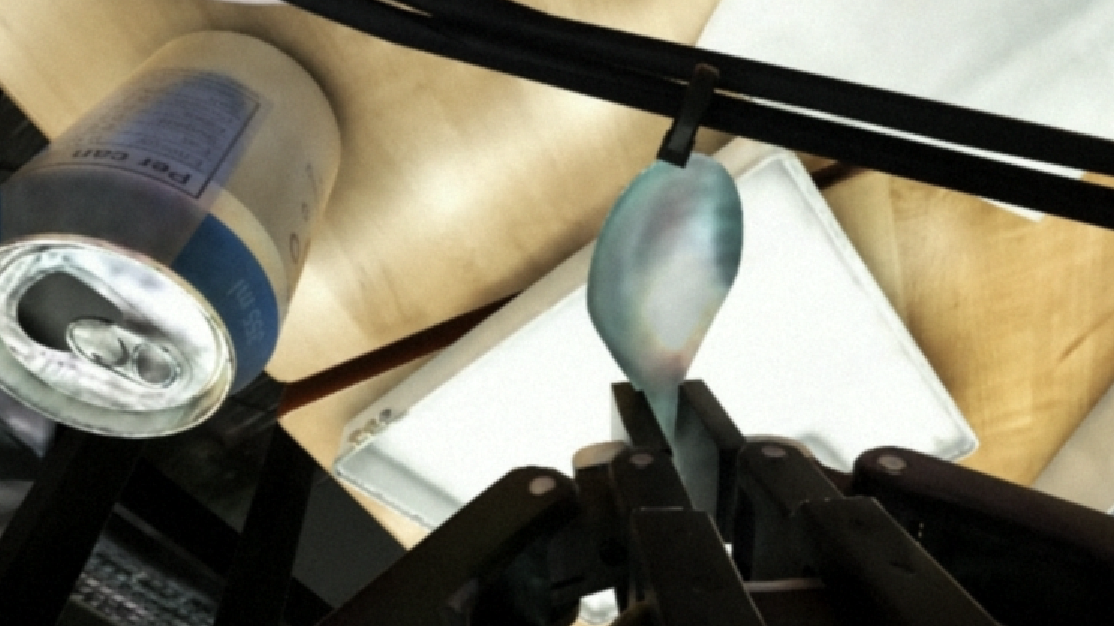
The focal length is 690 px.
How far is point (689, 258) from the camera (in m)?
0.148
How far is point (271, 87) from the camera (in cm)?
19.7
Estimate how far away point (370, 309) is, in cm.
29.2
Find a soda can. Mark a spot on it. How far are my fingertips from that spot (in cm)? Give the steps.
Where the fingertips would meet: pixel (654, 418), depth ≈ 16.8 cm
Soda can: pixel (125, 259), depth ≈ 13.7 cm
Ahead = object depth − fingertip depth = 13.7 − 16.8 = -3.1 cm
Right of the fingertips ≈ -11.1 cm
Down from the fingertips ≈ -3.4 cm
Straight-line distance = √(ahead² + right² + down²) = √((-3.1)² + (-11.1)² + (-3.4)²) = 12.0 cm
